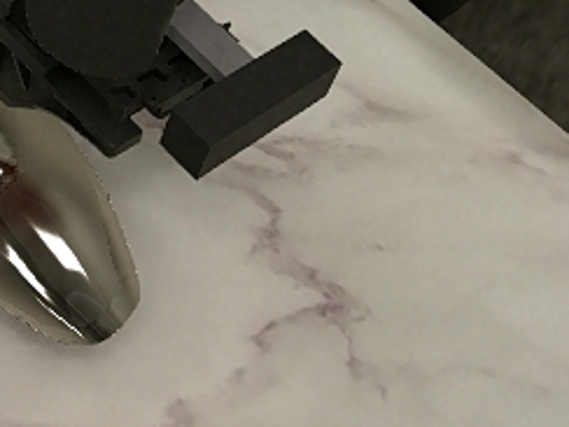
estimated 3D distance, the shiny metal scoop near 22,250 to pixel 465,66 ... 32.3 cm
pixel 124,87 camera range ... 66.6 cm
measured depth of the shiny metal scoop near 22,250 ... 81.3 cm
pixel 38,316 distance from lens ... 78.4 cm
